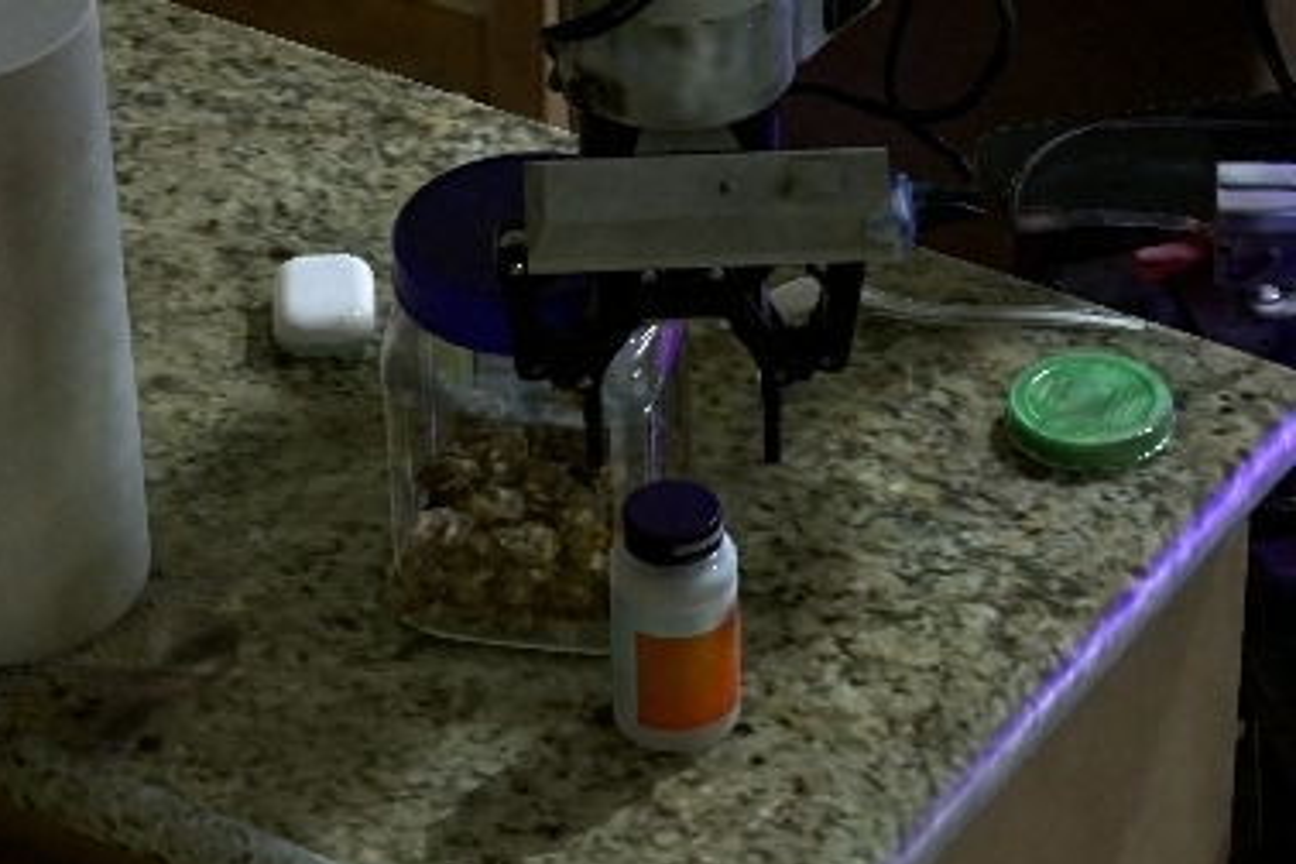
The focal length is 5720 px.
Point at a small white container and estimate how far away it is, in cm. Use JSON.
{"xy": [317, 320], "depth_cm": 251.0}
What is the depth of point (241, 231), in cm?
260.4
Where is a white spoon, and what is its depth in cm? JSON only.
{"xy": [1047, 317], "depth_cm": 251.6}
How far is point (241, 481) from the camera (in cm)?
245.3
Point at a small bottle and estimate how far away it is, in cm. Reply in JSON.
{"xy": [673, 660], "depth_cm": 226.3}
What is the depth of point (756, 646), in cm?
234.7
